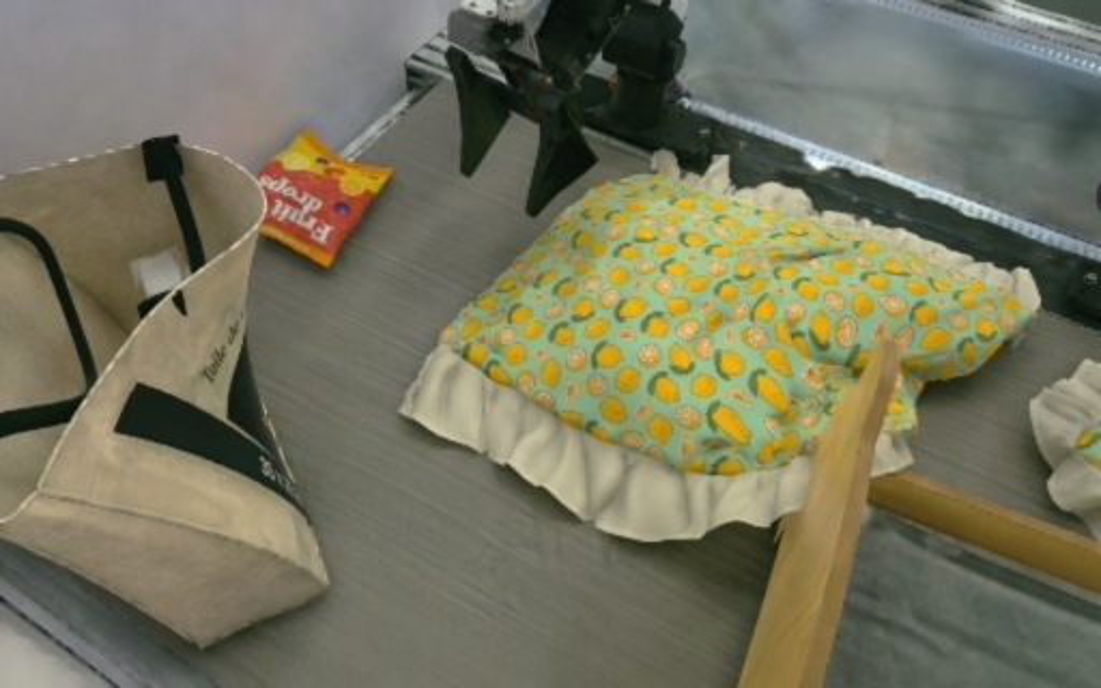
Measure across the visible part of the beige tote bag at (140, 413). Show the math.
Actual size ≈ 36.2 cm
Edges: (97, 152), (177, 632)
Size in the image = √((177 − 97)² + (632 − 152)²) = 487 px
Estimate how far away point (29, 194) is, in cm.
62.1
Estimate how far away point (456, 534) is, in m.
0.687
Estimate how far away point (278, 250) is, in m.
0.874
